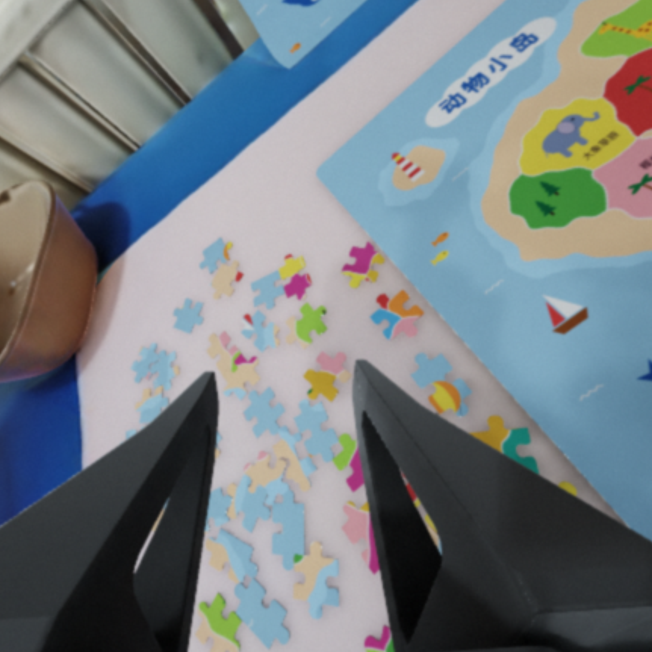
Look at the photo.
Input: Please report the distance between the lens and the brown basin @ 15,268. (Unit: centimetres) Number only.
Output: 46.1
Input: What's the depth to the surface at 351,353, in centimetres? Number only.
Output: 25.6
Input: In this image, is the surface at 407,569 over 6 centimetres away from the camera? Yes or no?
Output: Yes.
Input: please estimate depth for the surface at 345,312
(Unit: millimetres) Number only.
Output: 267
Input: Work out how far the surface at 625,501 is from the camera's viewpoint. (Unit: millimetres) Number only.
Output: 177
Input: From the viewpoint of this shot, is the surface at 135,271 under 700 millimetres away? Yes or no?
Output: Yes.
